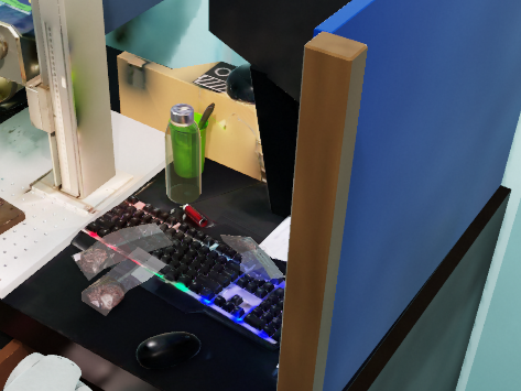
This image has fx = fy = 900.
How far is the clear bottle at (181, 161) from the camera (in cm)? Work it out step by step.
Real size ≈ 6.3 cm
Edge pixels: (165, 161), (200, 161)
Size in pixels = 200 - 165 = 35 px
Distance from the camera = focal length * real size / size in pixels = 900 * 6.3 / 35 = 162.0 cm
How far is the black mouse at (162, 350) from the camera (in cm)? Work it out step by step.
Real size ≈ 10.1 cm
Edge pixels: (136, 357), (200, 342)
Size in pixels = sqrt((200 - 136)^2 + (357 - 342)^2) = 66 px
Distance from the camera = focal length * real size / size in pixels = 900 * 10.1 / 66 = 137.7 cm
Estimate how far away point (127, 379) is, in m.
1.37
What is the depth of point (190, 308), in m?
1.45
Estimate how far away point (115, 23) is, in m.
1.68
